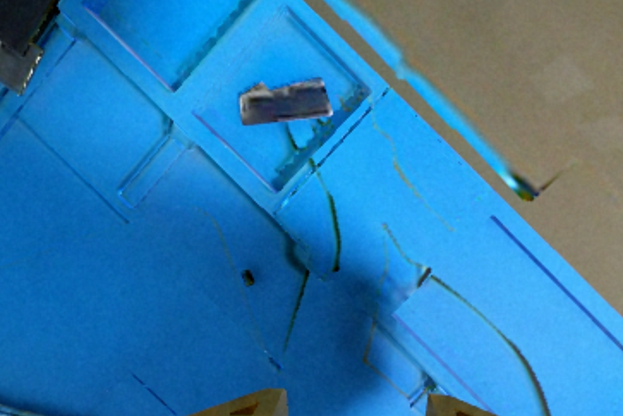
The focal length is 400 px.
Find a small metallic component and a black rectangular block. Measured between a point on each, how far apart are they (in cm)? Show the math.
Small metallic component: pixel (314, 98), depth ≈ 11.4 cm
Black rectangular block: pixel (18, 52), depth ≈ 11.7 cm
Gap in the image plane ≈ 8.8 cm
Depth gap = 11.7 - 11.4 = 0.3 cm
Distance = √(gap in the image plane² + depth gap²) = √(8.8² + 0.3²) = 8.8 cm
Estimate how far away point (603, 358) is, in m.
0.122
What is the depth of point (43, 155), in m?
0.125
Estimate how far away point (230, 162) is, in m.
0.113
